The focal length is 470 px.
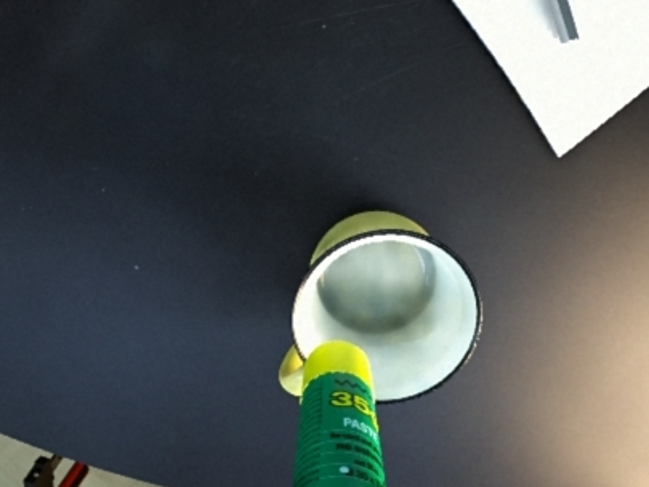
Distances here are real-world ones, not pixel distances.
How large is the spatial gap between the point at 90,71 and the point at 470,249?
0.953ft

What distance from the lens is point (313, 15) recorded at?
270mm

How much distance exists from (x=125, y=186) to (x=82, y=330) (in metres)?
0.12

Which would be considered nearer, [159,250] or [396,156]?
[396,156]

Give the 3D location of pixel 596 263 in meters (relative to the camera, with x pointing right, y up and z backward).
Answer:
(0.202, -0.015, -0.304)

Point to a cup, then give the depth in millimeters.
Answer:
[430,305], 295 millimeters

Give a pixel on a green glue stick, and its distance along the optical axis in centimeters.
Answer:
[340,423], 14.7 centimeters

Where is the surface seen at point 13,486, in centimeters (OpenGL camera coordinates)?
(-118.8, -92.5, -133.2)

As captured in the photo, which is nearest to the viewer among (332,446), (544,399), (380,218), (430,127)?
(332,446)

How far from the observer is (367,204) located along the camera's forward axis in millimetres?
299

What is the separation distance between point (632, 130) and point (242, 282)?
0.987 feet

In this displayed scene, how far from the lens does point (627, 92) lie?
0.27 metres

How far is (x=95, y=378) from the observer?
1.115 ft

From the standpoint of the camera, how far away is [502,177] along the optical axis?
11.49 inches

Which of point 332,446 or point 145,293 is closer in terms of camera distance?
point 332,446

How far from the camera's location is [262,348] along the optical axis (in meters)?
0.33

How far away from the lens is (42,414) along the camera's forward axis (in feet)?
1.16

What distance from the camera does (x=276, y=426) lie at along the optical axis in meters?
0.34

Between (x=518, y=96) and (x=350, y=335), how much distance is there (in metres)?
0.19
